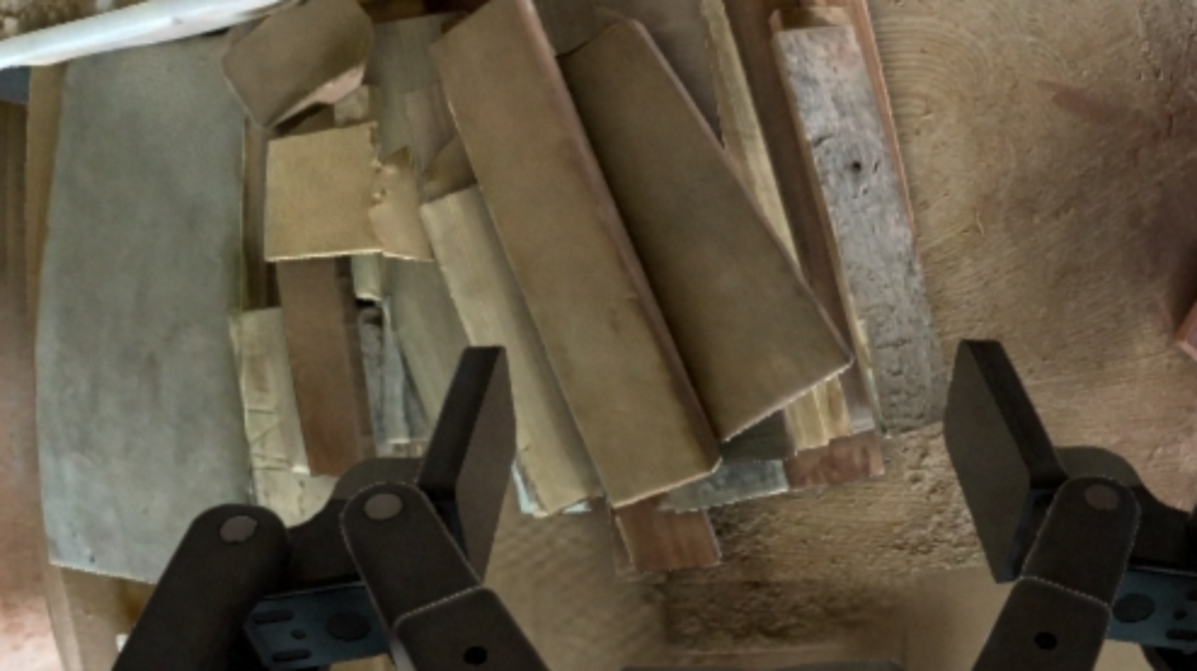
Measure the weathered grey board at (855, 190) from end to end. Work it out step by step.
Actual span ≈ 22.9 cm
Edges: (811, 27), (920, 428)
Span in pixels = √((920 - 811)² + (428 - 27)²) = 416 px
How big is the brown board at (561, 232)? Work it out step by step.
Actual span ≈ 24.8 cm
Edges: (471, 15), (669, 489)
Span in pixels = √((669 - 471)² + (489 - 15)²) = 514 px
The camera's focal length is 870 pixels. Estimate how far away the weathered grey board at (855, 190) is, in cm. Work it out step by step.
Distance = focal length × actual span / span in pixels = 870 × 22.9 / 416 = 47.9 cm
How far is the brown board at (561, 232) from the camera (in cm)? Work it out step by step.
Distance = focal length × actual span / span in pixels = 870 × 24.8 / 514 = 42.0 cm
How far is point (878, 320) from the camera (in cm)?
46.1
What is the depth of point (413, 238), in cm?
46.5
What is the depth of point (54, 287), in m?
0.53
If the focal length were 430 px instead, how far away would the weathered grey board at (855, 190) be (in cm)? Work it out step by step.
Distance = focal length × actual span / span in pixels = 430 × 22.9 / 416 = 23.7 cm
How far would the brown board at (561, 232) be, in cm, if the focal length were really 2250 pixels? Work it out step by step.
Distance = focal length × actual span / span in pixels = 2250 × 24.8 / 514 = 108.6 cm
